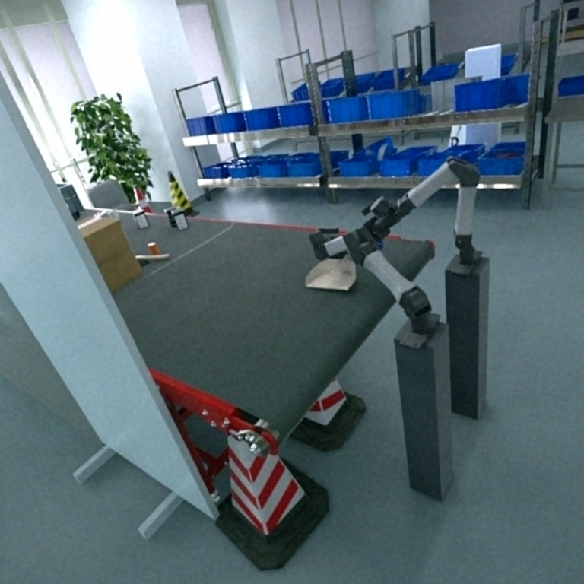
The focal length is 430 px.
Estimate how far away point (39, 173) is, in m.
1.127
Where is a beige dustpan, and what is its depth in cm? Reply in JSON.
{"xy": [341, 276], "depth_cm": 198.4}
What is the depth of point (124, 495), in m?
2.198
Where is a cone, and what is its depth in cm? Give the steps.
Pixel: (260, 518)
Opposite edges: (226, 536), (288, 462)
Span in the image = sqrt((288 - 226)^2 + (536 - 462)^2) = 97 px
Physical span ≈ 42.8 cm
Depth = focal length * physical span / span in the image = 430 * 42.8 / 97 = 189.7 cm
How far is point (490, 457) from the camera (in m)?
1.961
